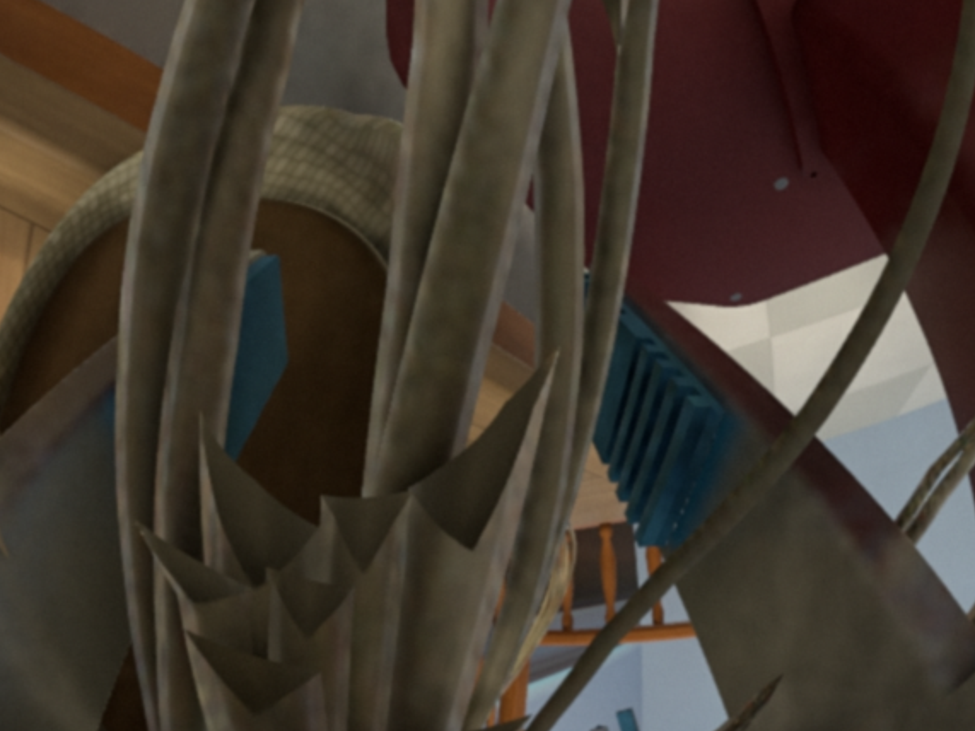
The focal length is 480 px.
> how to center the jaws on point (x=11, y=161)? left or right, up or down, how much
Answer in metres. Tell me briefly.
Adjust 0.207 metres to the left and 0.051 metres up.
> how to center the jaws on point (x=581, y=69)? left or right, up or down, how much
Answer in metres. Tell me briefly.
Adjust 0.086 metres to the right and 0.075 metres up.
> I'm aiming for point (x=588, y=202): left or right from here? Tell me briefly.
Going by the photo, right.
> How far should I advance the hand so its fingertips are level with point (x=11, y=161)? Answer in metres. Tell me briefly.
0.105 metres in the pointing direction.
